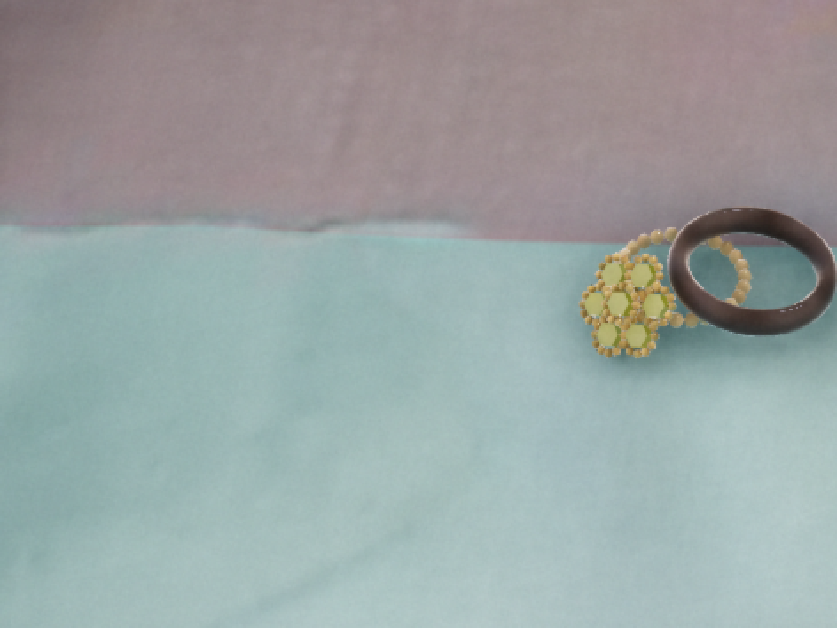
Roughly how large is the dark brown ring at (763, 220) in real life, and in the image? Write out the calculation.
Actual size ≈ 2.3 cm
Opposite edges: (668, 250), (835, 292)
Apparent size = √((835 − 668)² + (292 − 250)²) = 172 px
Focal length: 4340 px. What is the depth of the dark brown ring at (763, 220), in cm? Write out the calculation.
Depth = focal length × actual size / apparent size = 4340 × 2.3 / 172 = 58.0 cm
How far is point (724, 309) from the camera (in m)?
0.566
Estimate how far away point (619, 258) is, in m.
0.574
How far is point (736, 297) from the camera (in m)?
0.575
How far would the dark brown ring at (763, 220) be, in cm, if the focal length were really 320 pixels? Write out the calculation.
Depth = focal length × actual size / apparent size = 320 × 2.3 / 172 = 4.3 cm
